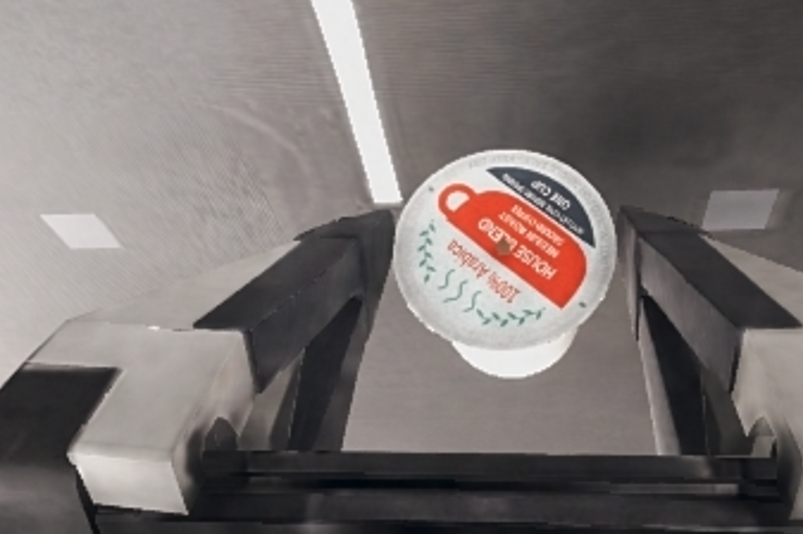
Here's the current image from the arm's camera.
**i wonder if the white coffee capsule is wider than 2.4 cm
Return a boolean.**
True

